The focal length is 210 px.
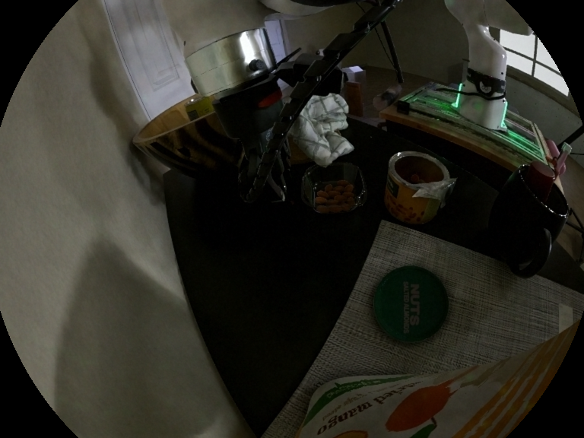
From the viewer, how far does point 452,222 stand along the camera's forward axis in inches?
9.41

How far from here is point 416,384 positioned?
91 millimetres

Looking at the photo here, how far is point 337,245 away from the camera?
0.26 metres

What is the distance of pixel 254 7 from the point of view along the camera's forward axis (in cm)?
12.1

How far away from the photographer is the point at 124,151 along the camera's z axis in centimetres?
26.6

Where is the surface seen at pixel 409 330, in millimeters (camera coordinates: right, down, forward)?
(114, 108, 163)

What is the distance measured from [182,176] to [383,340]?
514mm

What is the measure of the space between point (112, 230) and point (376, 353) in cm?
28.3

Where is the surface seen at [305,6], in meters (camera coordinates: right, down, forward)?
(0.011, -0.170, 0.107)

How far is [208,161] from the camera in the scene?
329 millimetres

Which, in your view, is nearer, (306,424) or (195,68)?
(306,424)

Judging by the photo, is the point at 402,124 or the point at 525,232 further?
the point at 402,124

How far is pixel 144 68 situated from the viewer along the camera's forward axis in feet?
1.93

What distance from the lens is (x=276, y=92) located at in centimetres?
18.6

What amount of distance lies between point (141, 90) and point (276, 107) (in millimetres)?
867

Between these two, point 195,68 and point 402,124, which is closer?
point 195,68

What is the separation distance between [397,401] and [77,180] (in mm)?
294
